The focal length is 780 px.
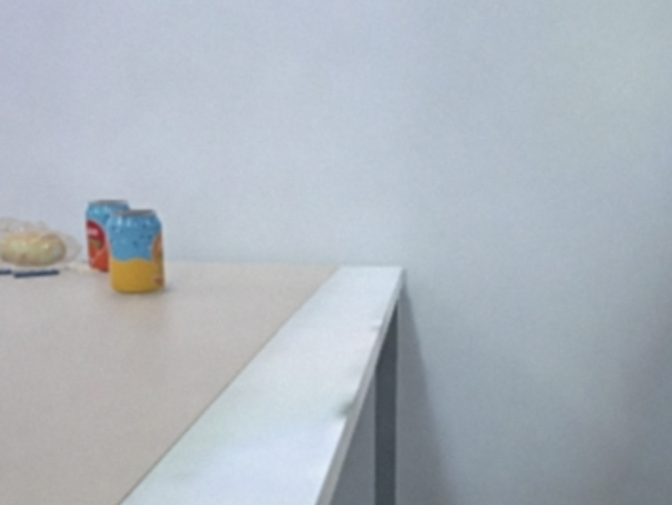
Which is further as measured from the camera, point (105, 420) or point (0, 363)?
point (0, 363)

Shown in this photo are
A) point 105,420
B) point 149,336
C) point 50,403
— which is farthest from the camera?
point 149,336

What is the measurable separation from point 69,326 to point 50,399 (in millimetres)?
222

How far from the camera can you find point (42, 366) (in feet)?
2.044

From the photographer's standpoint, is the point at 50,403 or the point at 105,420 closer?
the point at 105,420

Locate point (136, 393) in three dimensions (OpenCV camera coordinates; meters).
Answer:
(-0.141, 0.100, 0.554)

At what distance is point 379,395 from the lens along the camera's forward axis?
3.434 ft

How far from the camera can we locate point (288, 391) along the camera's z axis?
0.561 metres

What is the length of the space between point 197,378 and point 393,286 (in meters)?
0.420

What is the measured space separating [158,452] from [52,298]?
49.9 centimetres

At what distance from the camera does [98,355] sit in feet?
2.148

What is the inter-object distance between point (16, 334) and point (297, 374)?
291mm

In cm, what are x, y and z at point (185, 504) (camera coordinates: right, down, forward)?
(-7.5, 12.6, 38.6)

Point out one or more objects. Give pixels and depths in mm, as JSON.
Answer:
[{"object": "yellow bread", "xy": [42, 254], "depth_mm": 1073}]

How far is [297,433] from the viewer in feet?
1.570

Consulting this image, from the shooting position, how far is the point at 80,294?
0.915m

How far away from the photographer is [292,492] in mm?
396

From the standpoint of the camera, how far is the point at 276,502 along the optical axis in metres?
0.386
